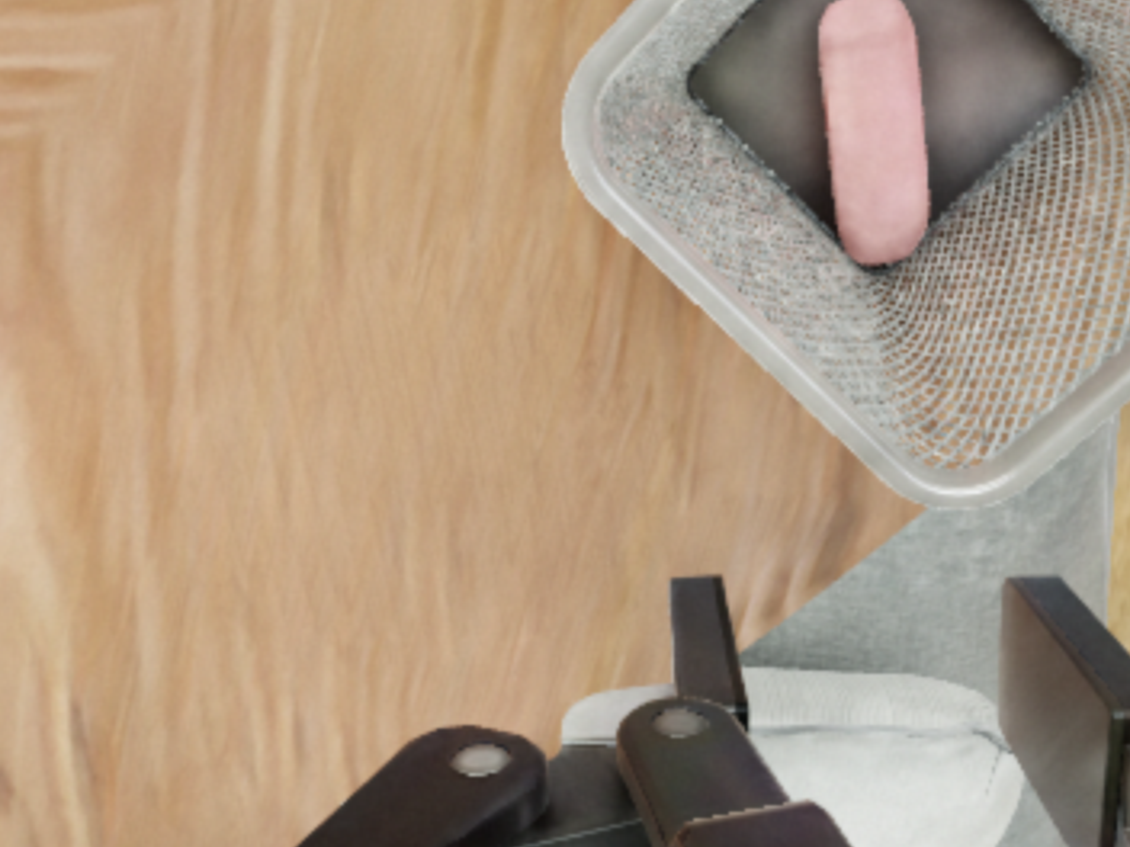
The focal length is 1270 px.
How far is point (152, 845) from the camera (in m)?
0.38
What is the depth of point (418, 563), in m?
0.34
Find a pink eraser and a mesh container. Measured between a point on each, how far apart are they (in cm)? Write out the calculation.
Pink eraser: pixel (861, 30), depth ≈ 27.7 cm
Mesh container: pixel (964, 11), depth ≈ 28.4 cm
Difference in the image plane ≈ 2.5 cm
Depth difference = 28.4 - 27.7 = 0.7 cm
Straight-line distance = √(difference in the image plane² + depth difference²) = √(2.5² + 0.7²) = 2.6 cm
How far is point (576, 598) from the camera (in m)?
0.34
